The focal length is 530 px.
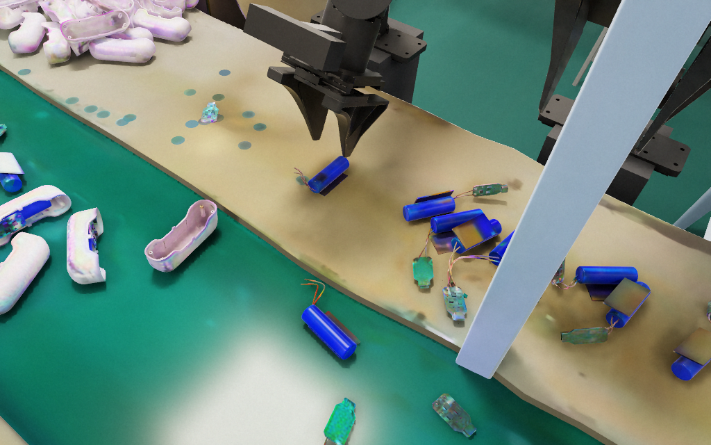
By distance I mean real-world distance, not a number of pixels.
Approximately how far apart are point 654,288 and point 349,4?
42.6cm

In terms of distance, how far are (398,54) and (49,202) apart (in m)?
0.544

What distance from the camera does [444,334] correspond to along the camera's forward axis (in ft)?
1.656

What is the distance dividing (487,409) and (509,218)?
23.3 cm

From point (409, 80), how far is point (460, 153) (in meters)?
0.319

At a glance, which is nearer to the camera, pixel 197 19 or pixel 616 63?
pixel 616 63

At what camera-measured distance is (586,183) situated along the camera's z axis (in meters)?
0.302

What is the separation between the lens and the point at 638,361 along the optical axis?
0.499 m

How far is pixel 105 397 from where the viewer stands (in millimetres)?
454

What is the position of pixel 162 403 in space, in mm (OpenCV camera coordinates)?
(-166, 155, 454)

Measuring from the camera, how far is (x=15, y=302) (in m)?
0.502

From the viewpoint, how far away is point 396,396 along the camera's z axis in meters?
0.472

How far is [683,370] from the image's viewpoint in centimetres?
48.1

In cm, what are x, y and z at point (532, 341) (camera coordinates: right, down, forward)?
(16.9, 11.4, 50.6)

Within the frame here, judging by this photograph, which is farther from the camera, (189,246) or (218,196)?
(218,196)

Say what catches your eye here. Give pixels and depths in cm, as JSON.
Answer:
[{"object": "blue battery", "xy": [332, 173], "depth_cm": 62.3}, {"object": "pink shell", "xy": [32, 30], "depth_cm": 77.5}, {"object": "grey post", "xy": [650, 64], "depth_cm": 24.4}]

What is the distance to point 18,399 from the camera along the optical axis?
448 mm

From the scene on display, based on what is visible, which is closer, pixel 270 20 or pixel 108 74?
pixel 270 20
